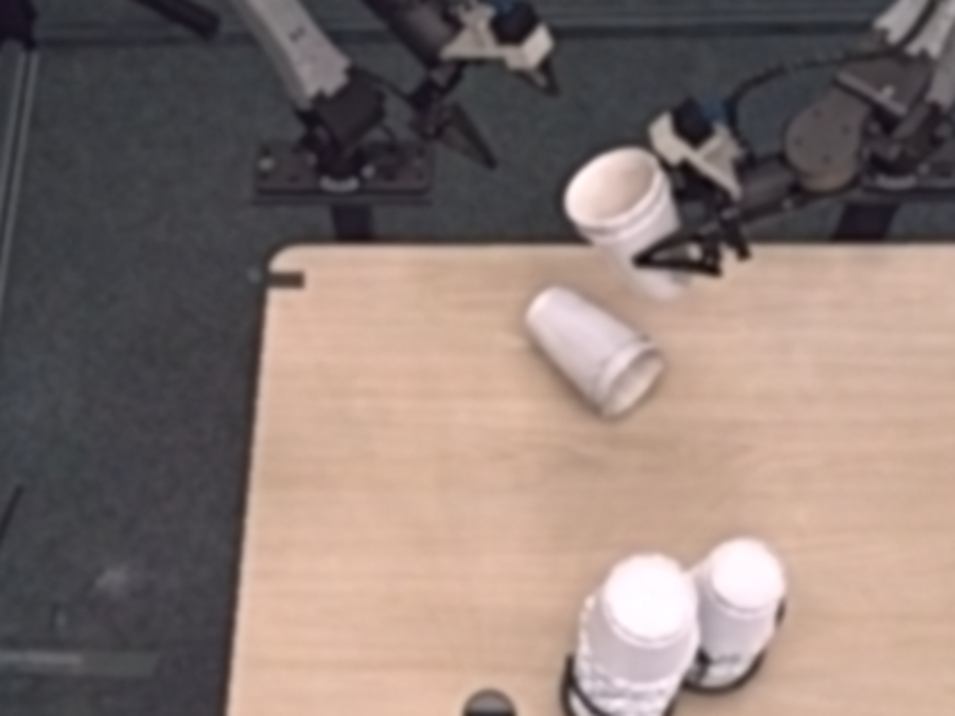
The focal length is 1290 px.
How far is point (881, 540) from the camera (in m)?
1.267
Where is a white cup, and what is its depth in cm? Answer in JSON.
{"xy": [579, 342], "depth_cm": 129.6}
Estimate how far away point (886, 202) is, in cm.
144.3
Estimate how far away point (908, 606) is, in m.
1.237
